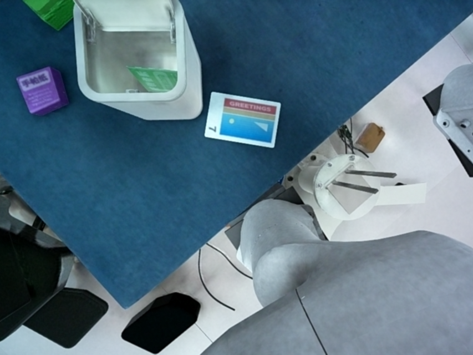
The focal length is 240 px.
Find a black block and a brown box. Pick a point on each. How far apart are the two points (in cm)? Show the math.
Black block: at (159, 335), depth ≈ 111.4 cm
Brown box: at (364, 138), depth ≈ 116.5 cm
Gap across the image ≈ 132.9 cm
Depth gap = 116.5 - 111.4 = 5.1 cm
Distance = √(gap across the image² + depth gap²) = √(132.9² + 5.1²) = 133.0 cm
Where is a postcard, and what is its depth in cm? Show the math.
Location: (260, 128)
Opposite edges: (207, 114), (277, 125)
Size in pixels = √((277 - 207)² + (125 - 114)²) = 71 px
Physical size ≈ 14.2 cm
Depth = focal length · physical size / size in pixels = 240 · 14.2 / 71 = 48.0 cm
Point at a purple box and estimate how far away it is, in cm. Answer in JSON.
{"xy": [37, 92], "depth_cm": 44.5}
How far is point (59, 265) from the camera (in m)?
0.738
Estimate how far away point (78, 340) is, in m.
0.793
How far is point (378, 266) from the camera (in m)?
0.162
